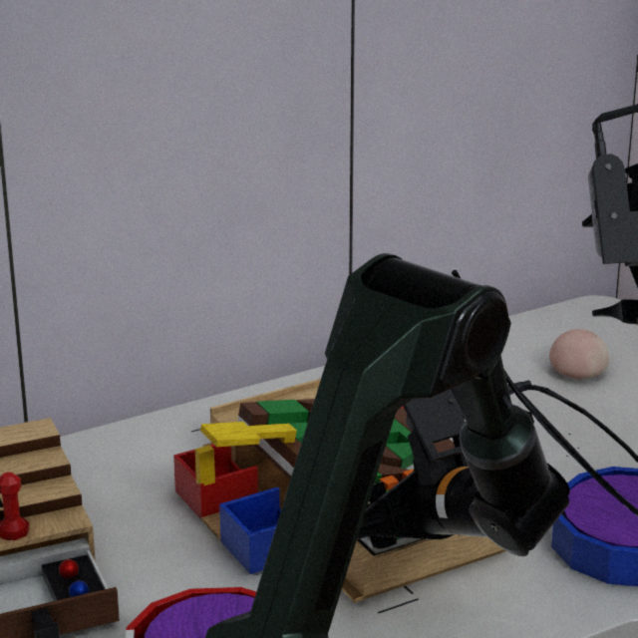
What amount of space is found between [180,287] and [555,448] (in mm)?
446

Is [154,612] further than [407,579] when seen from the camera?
No

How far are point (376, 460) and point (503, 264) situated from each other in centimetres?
98.5

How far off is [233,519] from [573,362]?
1.692 feet

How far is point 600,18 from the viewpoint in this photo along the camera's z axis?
74.58 inches

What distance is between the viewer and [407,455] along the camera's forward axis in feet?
5.09

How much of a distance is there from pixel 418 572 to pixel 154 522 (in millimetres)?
274

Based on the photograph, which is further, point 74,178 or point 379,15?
point 379,15

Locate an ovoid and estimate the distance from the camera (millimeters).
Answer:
(584,363), 1799 millimeters

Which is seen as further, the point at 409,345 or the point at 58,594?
the point at 58,594

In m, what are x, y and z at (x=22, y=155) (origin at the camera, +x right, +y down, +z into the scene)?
(-0.299, -0.166, 1.584)

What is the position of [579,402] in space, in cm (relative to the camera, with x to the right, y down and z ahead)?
(29.4, 9.4, 177.2)

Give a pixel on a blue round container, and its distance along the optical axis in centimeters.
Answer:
(595, 560), 145.1 centimeters

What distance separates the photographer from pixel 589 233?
202.1 cm

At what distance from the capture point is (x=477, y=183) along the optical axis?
1898mm

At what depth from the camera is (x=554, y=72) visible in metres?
1.89

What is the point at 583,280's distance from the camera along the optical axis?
204.7cm

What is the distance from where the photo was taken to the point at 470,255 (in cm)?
193.5

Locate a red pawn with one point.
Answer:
(11, 486)

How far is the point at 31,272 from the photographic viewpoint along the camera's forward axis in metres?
1.64
